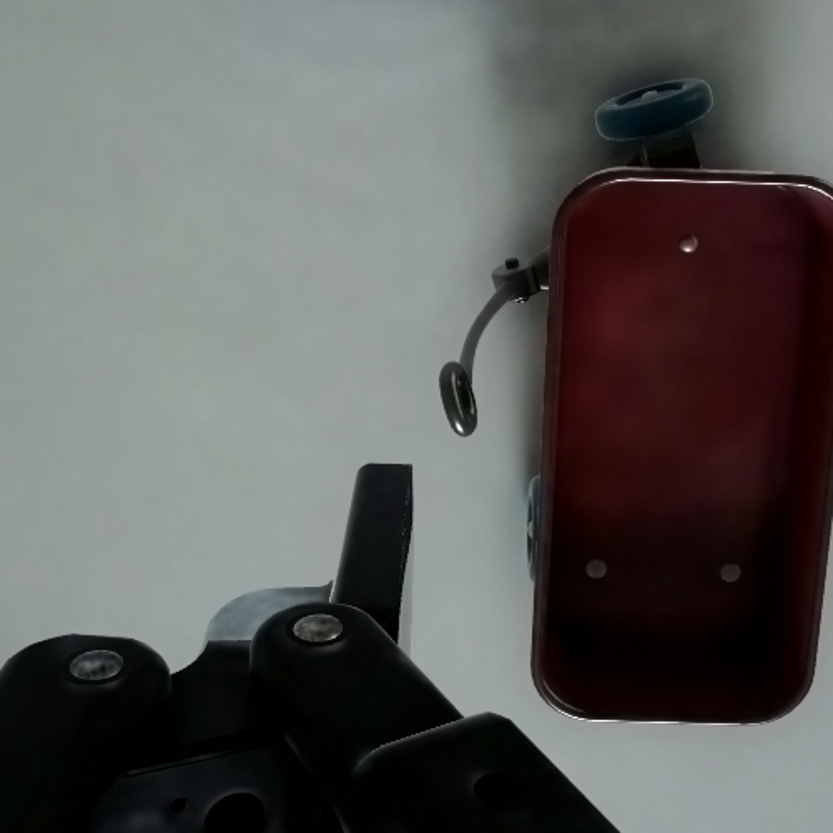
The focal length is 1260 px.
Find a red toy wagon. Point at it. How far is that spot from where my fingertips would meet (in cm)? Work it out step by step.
Where the fingertips would meet: pixel (669, 517), depth ≈ 16.6 cm
Red toy wagon: pixel (692, 468), depth ≈ 23.0 cm
Ahead = object depth - fingertip depth = 23.0 - 16.6 = 6.4 cm
Right of the fingertips ≈ 1.5 cm
Down from the fingertips ≈ 0.5 cm
Distance = sqrt(ahead^2 + right^2 + down^2) = sqrt(6.4^2 + 1.5^2 + 0.5^2) = 6.6 cm
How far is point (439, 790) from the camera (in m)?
0.086
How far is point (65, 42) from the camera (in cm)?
23.5
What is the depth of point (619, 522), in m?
0.232
